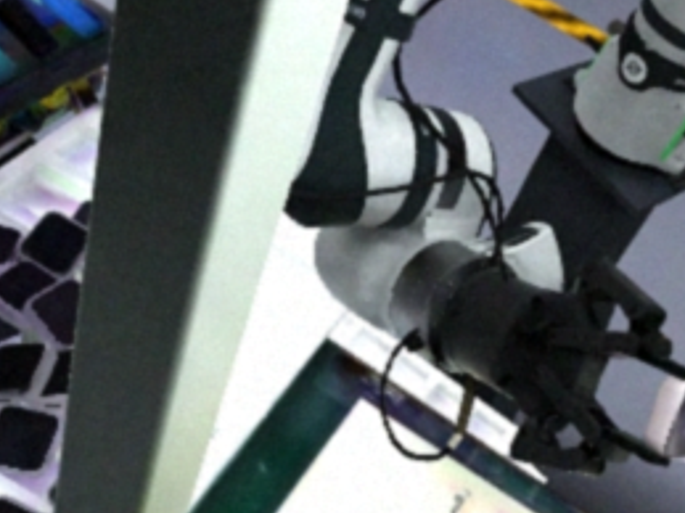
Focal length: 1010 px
Prompt: Can you tell how far pixel (x=43, y=371) is from the camera?
Response: 31.8 inches

Prompt: Estimate the camera's range to pixel (x=601, y=207).
Response: 49.9 inches

Prompt: Guess how far pixel (x=247, y=85) is from the lens.
Response: 10.4 inches

Prompt: Please identify which of pixel (x=88, y=54) and pixel (x=115, y=440) is nearest the camera.
Response: pixel (x=115, y=440)

Prompt: How far is pixel (x=337, y=234) from me, looking through this camera?
Response: 32.0 inches

Prompt: How far is pixel (x=493, y=281) from where the picture was taken?
Response: 27.1 inches

